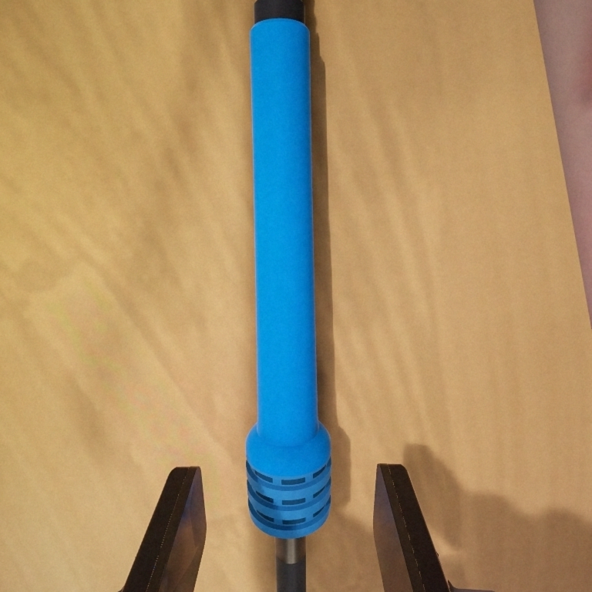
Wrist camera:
Tell me the depth offset from pixel (79, 254) to pixel (134, 462). A rough figure will do.
0.02 m

depth check: pixel (3, 460) vs pixel (270, 401), which is farther
pixel (3, 460)

Based on this photo, what's the distance between the blue soldering iron at pixel (280, 430) and pixel (52, 52)? A rough figure will do.
0.10 m

For pixel (149, 361) and pixel (52, 52), which is farther from the camera?
pixel (149, 361)

